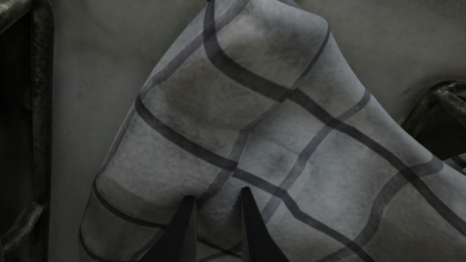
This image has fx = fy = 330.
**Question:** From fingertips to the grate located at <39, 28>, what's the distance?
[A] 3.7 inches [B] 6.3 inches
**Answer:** [A] 3.7 inches

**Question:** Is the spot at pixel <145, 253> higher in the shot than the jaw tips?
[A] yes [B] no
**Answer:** [B] no

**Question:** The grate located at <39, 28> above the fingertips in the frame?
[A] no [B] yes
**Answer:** [B] yes

